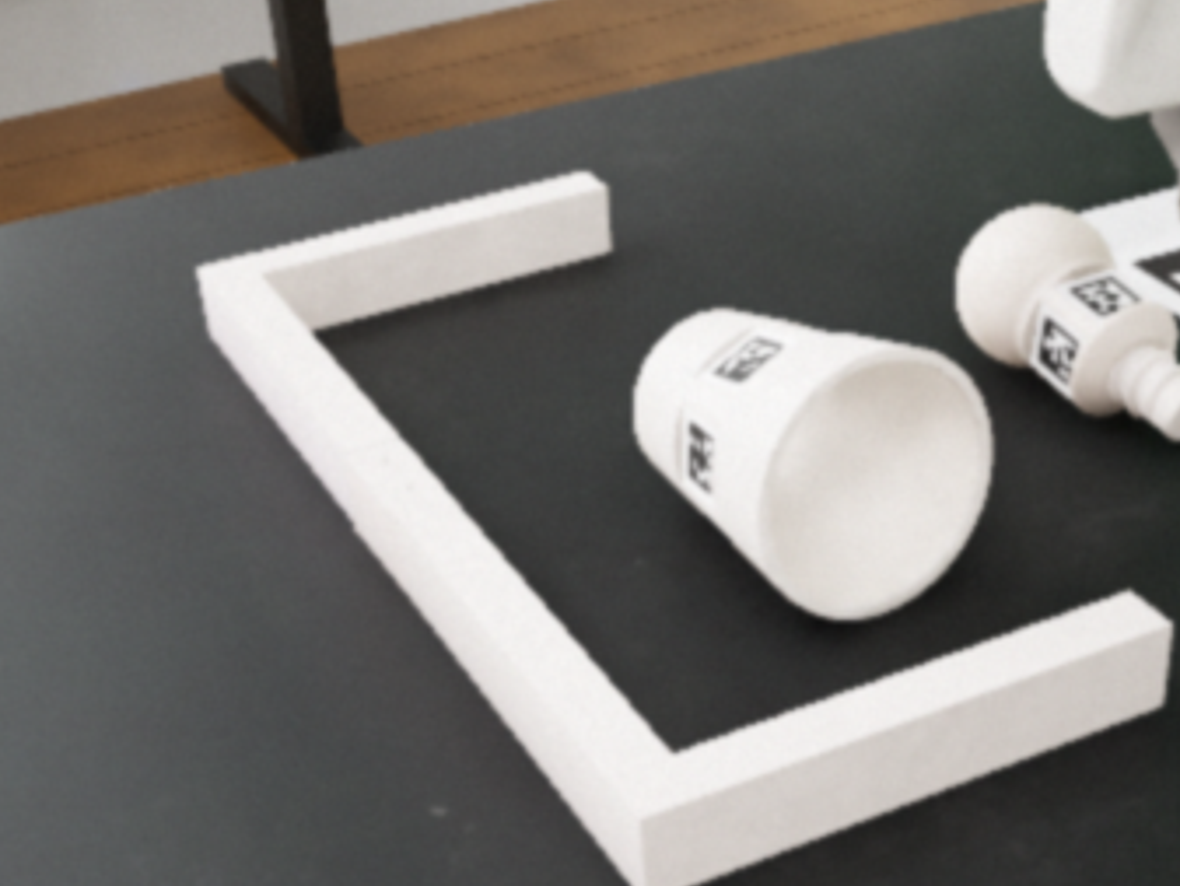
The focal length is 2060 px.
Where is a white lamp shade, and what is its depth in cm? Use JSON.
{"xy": [852, 520], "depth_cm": 67.4}
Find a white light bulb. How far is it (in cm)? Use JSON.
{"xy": [1031, 278], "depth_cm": 72.7}
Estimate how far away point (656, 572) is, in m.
0.671
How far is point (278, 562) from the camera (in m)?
0.689
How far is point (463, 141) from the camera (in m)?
0.979
